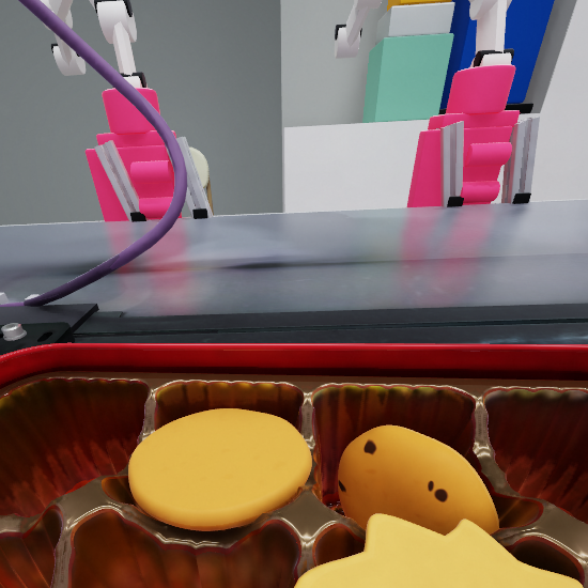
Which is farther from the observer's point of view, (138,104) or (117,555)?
(138,104)

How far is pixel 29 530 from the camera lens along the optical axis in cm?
5.5

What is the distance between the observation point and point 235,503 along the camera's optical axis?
0.056 metres

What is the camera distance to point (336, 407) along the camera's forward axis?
0.309ft

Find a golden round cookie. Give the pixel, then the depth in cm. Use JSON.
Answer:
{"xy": [206, 468], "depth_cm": 6.6}

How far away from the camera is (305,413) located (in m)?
0.087

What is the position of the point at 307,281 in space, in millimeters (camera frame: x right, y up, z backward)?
(8, 1, -325)

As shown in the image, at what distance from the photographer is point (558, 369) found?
3.89 inches

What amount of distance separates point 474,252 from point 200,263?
0.920 feet

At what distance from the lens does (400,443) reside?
0.078m

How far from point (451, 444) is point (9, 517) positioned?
10.9 centimetres

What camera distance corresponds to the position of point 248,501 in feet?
0.184

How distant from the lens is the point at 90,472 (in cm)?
10.3

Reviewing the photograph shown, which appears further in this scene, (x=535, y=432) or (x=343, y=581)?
(x=535, y=432)

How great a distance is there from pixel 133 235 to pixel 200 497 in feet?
1.723

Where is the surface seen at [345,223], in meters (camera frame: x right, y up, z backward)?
(0.067, 0.080, -0.559)

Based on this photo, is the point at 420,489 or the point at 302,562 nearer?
the point at 302,562

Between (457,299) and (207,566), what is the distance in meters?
0.266
